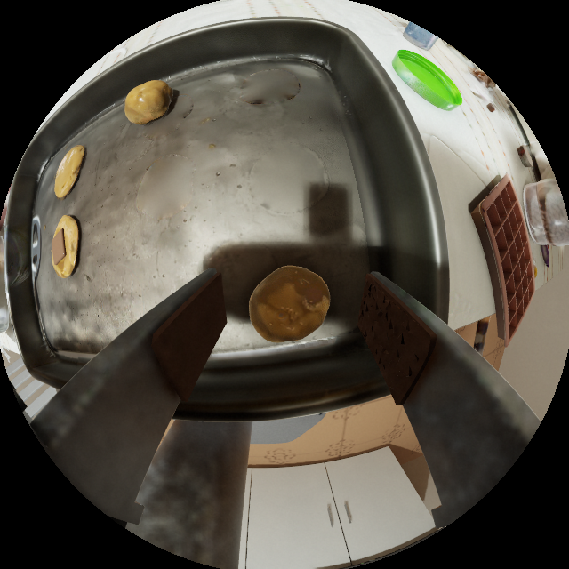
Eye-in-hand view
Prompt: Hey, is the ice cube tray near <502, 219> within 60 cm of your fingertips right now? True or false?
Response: true

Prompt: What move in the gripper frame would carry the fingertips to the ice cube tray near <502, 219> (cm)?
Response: It's 23.5 cm to the right, 6.2 cm up and 6.5 cm forward.

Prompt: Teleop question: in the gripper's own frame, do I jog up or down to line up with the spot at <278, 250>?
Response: To aim directly at the spot at <278, 250>, the end effector must shift, in its own frame, up.

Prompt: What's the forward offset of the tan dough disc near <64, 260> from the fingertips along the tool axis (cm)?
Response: 2.2 cm ahead.

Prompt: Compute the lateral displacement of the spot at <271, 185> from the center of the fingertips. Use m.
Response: 0.014 m to the left, more or less.

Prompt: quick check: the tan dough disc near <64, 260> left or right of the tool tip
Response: The answer is left.

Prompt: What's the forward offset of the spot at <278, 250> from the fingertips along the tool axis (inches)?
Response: 1.8 in ahead.

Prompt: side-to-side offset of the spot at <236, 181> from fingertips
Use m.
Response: Probably 0.037 m to the left.

